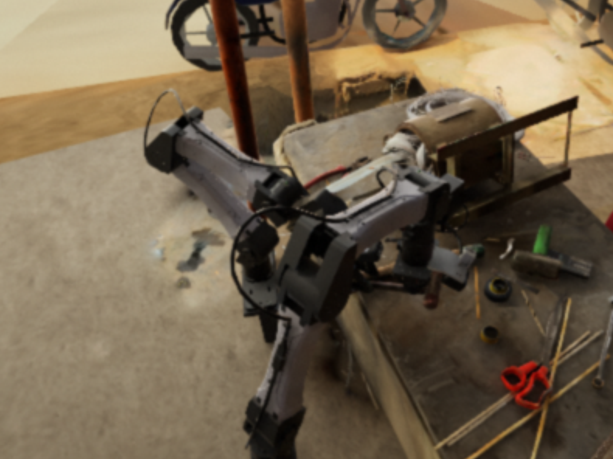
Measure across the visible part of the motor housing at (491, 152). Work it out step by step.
Actual size ≈ 27.1 cm
Edges: (470, 99), (512, 204)
Apparent size = √((512 - 470)² + (204 - 99)²) = 113 px
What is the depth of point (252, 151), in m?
1.32
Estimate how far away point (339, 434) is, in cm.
126.0
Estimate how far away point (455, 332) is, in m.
1.13
